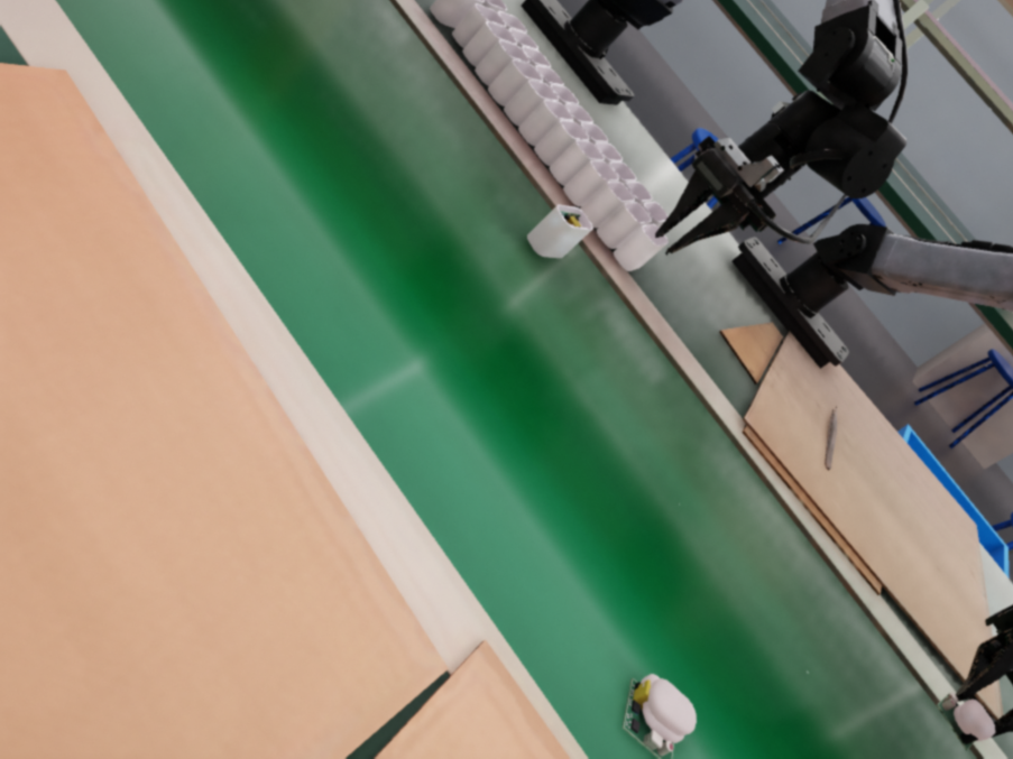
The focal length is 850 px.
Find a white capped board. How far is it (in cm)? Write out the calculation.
Location: (646, 705)
Endpoints: (629, 691), (684, 737)
Apparent size = √((684 − 629)² + (737 − 691)²) = 72 px
Actual size ≈ 4.0 cm
Distance from the camera = focal length × actual size / apparent size = 850 × 4.0 / 72 = 47.2 cm
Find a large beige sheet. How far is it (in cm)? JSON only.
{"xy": [793, 414], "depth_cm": 92.9}
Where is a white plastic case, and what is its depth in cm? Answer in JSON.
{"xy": [625, 253], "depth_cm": 85.9}
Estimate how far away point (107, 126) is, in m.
0.479
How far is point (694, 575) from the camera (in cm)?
62.5
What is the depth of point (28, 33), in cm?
48.0
